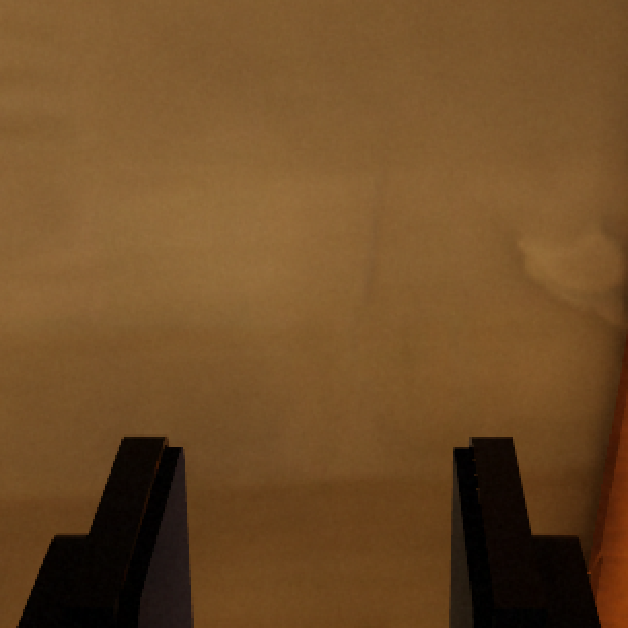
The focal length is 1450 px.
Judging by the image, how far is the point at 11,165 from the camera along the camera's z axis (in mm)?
239

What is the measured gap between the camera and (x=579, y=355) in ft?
0.809

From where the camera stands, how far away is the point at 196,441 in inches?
9.98

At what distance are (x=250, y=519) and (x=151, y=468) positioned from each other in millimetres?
92

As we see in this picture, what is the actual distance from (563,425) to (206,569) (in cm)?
6.8

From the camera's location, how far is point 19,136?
0.238 m

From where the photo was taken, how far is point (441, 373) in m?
0.248

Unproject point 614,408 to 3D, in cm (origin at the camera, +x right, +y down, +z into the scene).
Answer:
(5.2, 1.6, 24.9)

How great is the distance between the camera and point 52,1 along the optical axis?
23.1cm

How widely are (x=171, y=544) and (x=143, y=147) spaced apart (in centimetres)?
8.9

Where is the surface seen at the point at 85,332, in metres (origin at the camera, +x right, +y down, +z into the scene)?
(-0.039, 0.003, 0.248)

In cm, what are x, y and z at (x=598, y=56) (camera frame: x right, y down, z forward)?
(4.6, -4.1, 23.1)

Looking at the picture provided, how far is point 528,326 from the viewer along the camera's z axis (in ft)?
0.804

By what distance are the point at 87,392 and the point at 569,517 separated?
8.7cm

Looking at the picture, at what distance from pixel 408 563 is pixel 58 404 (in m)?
0.068

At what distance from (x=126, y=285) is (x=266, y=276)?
24 mm

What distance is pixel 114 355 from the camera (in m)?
0.249

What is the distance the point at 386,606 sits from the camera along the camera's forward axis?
26.2 cm
